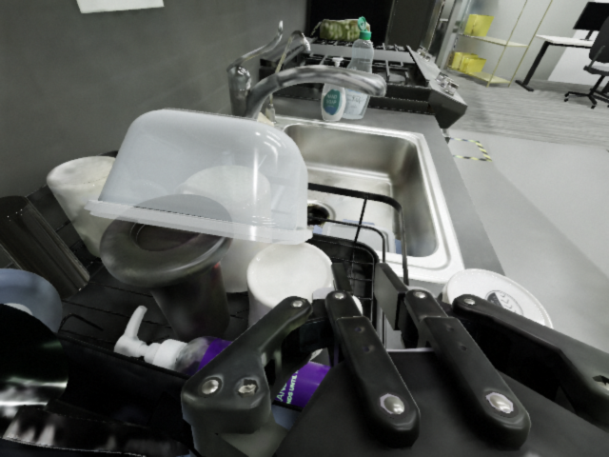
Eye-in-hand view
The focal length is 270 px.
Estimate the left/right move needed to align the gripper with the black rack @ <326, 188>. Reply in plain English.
In the left-right direction, the black rack @ <326, 188> is displaced from the claw by 0.4 centimetres left.
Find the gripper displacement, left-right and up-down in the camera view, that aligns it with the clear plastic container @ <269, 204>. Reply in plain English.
To line the gripper up with the clear plastic container @ <269, 204>, it should move 5.7 centimetres left and 3.7 centimetres up.
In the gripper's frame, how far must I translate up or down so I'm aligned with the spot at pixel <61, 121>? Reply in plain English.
The TCP, moving up or down in gripper coordinates to center on the spot at pixel <61, 121>, needs to go 10.8 centimetres up.
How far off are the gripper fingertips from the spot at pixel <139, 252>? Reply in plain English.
The gap between the jaw tips and the spot at pixel <139, 252> is about 13.8 centimetres.
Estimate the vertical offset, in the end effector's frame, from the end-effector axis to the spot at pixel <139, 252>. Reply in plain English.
The up/down move of the end effector in its own frame that lines it up with the spot at pixel <139, 252> is 1.1 centimetres up.
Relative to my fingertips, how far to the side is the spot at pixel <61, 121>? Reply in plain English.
The lateral shift required before the jaws line up with the spot at pixel <61, 121> is 32.9 centimetres left.
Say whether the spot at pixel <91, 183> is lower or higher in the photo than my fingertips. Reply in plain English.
In the photo, the spot at pixel <91, 183> appears higher than the fingertips.
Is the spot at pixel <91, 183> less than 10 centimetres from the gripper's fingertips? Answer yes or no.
no
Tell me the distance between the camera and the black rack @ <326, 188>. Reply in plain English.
The z-distance from the camera to the black rack @ <326, 188> is 33.8 centimetres.
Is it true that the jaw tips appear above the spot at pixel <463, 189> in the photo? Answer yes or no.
No.
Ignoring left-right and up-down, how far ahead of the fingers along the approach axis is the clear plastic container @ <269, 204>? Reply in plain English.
The clear plastic container @ <269, 204> lies ahead of the gripper tips, along the gripper axis, by 4.3 centimetres.
